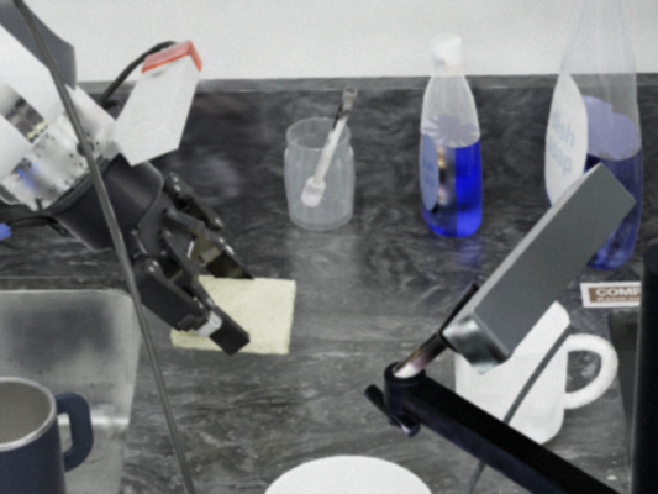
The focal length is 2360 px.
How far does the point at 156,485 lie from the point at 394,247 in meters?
0.345

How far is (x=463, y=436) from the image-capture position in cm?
137.8

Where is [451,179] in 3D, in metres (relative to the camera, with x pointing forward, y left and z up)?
(1.888, -0.098, 0.054)

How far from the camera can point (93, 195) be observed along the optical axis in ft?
5.468

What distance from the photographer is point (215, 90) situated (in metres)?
1.929

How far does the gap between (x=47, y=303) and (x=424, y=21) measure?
0.380 m

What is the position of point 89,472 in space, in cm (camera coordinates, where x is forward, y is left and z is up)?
(191.2, 19.4, -18.2)

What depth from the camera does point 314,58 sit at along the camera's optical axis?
193.2cm

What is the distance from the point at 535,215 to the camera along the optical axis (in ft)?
6.383

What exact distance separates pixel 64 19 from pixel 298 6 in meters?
0.190

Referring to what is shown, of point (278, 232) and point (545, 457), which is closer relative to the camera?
point (545, 457)

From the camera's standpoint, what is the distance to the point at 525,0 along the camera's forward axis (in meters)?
1.899

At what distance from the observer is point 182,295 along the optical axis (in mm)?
1674

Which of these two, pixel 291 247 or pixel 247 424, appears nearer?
pixel 247 424

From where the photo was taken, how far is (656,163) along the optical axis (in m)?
1.958

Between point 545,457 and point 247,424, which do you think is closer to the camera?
point 545,457

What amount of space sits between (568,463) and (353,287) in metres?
0.545
